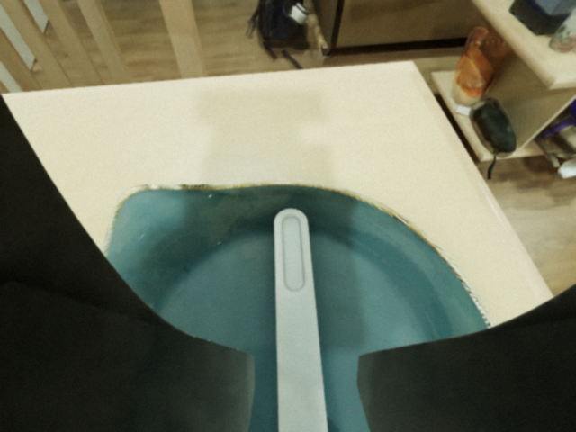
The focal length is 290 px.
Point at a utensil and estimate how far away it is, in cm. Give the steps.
Pixel: (291, 293)
Edge pixels: (276, 321), (317, 320)
Size in pixels = √((317 - 276)² + (321 - 320)²) = 41 px
Real size ≈ 1.9 cm
Depth = focal length × real size / size in pixels = 290 × 1.9 / 41 = 13.4 cm
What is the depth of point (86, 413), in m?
0.020
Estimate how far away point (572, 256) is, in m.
1.020
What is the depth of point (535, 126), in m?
1.012
